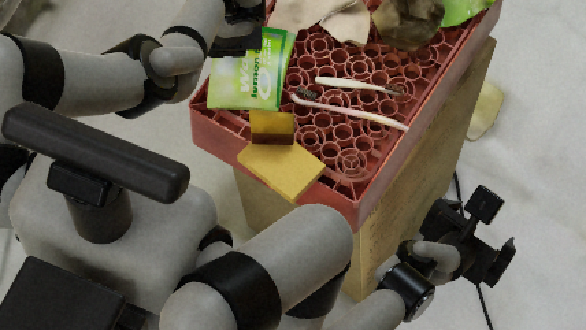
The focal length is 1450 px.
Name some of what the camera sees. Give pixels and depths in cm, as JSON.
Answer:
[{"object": "pale yellow sponge", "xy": [289, 162], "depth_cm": 212.2}, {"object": "dark yellow sponge", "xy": [269, 123], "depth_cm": 210.0}, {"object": "dirty brown rag", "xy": [415, 17], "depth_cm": 218.1}, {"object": "white toothbrush", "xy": [388, 86], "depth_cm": 217.9}]

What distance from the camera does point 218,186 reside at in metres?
2.81

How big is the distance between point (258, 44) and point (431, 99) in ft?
0.97

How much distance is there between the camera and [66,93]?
1.55 m

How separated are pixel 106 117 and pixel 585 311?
3.293 feet

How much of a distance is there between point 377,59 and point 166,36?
50.6 cm

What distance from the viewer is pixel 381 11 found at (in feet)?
7.25

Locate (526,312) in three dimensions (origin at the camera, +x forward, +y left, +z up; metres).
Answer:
(2.708, -0.438, -0.277)

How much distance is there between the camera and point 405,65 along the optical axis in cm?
223.3

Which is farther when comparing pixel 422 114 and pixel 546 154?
pixel 546 154

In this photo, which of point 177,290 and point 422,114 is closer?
point 177,290

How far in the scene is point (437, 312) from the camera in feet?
8.88

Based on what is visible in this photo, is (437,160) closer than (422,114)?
No

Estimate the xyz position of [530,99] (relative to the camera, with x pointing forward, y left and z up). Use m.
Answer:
(2.893, -0.477, 0.132)

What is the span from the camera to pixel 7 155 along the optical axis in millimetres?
1474

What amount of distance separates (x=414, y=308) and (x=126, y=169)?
2.260 feet

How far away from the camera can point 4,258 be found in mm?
2748

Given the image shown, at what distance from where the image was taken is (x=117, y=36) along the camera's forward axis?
9.667 ft
